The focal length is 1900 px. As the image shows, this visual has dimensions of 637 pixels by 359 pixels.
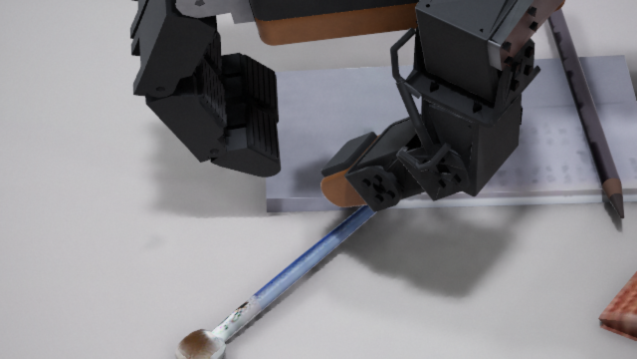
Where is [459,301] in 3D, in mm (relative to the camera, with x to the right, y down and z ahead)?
(60, 52, 816)

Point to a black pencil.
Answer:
[560,25]

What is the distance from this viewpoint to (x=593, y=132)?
879 millimetres

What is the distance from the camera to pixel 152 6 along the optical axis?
0.743m

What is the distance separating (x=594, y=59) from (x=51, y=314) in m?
0.304

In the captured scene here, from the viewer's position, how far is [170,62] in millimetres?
745

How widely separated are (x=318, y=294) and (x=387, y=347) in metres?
0.043

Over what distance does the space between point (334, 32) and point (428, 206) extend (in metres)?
0.161

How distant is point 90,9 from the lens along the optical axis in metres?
0.989

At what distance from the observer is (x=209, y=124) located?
2.571 feet

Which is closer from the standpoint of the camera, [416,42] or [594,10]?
[416,42]

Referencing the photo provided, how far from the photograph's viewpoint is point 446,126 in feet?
2.328

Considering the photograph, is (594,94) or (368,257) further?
(594,94)

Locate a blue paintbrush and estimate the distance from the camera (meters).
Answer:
[209,341], 0.784 meters

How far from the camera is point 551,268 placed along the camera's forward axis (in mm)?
832

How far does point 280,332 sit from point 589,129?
18.5 cm

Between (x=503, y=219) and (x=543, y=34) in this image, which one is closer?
(x=503, y=219)

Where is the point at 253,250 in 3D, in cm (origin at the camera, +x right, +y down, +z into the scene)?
(-2.9, 3.1, 84.2)

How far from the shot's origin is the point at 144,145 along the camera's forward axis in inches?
35.45
